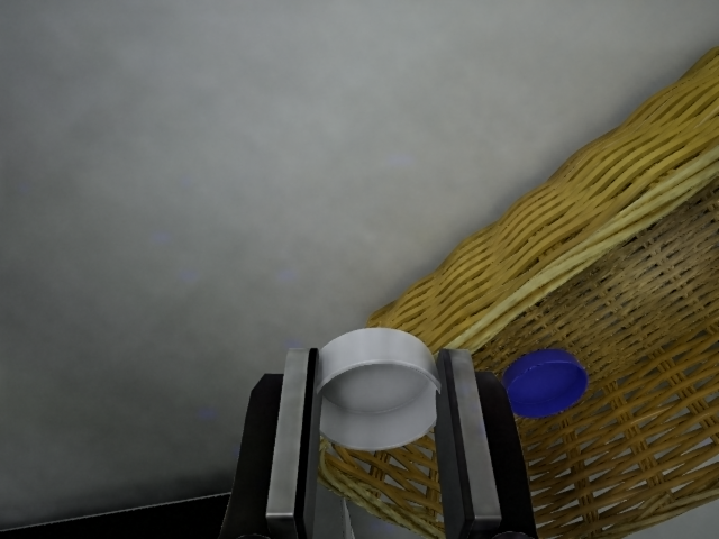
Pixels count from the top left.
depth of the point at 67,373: 0.24 m
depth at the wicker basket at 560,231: 0.16 m
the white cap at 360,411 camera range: 0.13 m
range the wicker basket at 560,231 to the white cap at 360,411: 0.08 m
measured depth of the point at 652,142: 0.15 m
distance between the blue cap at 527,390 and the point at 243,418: 0.14 m
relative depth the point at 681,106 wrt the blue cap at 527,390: -0.10 m
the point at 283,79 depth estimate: 0.17 m
